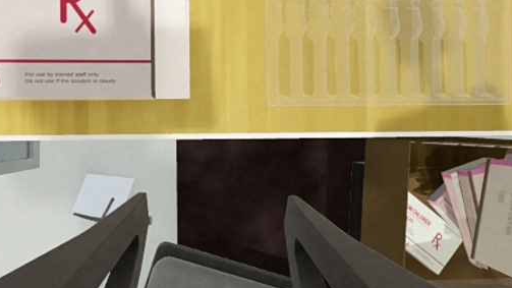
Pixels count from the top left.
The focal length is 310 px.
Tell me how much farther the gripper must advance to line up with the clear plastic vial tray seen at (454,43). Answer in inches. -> 6.6 inches
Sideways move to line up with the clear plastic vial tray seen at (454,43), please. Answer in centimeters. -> 18.8 centimeters to the right
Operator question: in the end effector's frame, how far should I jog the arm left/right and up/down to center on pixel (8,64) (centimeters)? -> 14.1 centimeters to the left, 1.9 centimeters up
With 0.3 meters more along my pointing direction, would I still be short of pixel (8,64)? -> No
